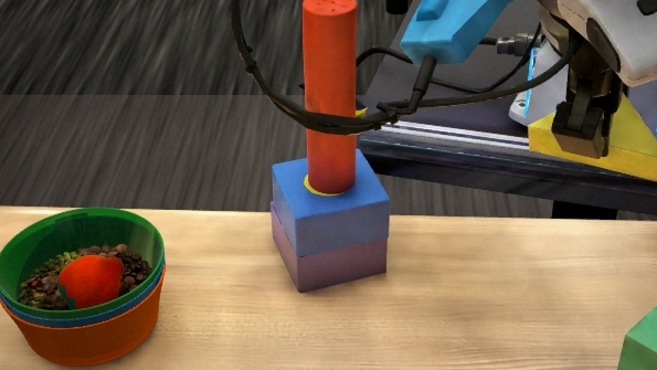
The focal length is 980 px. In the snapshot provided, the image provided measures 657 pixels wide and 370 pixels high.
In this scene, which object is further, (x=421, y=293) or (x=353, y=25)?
(x=421, y=293)

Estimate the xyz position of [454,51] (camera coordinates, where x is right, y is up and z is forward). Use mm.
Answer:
(74, 79, 575)

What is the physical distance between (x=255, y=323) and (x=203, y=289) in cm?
5.8

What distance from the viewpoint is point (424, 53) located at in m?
0.59

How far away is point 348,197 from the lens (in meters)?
0.75

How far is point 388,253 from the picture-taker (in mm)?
807

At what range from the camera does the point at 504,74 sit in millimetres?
1261

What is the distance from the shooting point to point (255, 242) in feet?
2.70

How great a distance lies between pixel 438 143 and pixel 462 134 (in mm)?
29

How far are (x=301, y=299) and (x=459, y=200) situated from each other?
70.23 inches

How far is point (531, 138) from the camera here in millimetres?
737

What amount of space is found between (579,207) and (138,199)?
1.54m

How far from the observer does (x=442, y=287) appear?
77.1cm

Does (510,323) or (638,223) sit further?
(638,223)

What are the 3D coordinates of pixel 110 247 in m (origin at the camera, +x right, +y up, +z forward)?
(-0.169, -0.049, 0.764)

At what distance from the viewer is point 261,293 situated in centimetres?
77.0

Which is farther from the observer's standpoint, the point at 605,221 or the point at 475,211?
the point at 475,211
